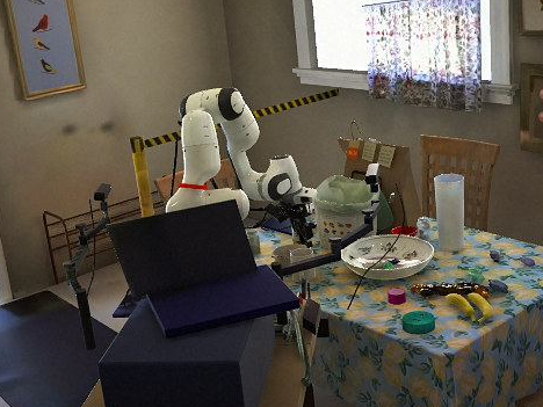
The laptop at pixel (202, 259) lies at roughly 2.32 m from the camera.
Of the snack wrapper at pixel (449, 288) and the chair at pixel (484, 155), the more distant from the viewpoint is the chair.
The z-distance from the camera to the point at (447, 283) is 2.84 m.
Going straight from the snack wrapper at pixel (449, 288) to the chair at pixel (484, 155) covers 1.13 m.
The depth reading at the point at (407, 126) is 4.64 m.
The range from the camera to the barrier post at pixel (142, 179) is 4.23 m.
